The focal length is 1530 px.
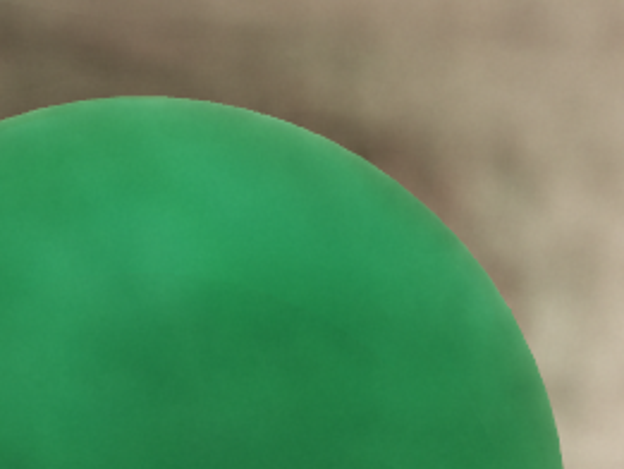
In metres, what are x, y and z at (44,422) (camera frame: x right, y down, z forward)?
(-0.015, 0.011, 0.085)

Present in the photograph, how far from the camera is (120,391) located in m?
0.086

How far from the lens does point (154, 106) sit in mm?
105

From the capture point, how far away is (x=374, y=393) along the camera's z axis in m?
0.090

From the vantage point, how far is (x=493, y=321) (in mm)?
103

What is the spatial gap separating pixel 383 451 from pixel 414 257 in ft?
0.050

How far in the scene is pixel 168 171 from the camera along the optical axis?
9.6 centimetres

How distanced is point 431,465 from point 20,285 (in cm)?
2.7

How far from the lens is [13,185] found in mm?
95

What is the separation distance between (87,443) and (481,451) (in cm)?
2.5

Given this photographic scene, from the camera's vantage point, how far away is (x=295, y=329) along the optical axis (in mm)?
90

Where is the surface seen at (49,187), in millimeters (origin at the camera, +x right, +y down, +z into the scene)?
(-16, -3, 94)

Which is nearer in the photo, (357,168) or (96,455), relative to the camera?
(96,455)

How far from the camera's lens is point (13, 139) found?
0.331 ft

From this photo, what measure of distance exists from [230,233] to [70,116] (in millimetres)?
18

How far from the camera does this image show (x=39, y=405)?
0.085 meters

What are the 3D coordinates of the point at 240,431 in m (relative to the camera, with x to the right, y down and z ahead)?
(-0.004, 0.011, 0.086)
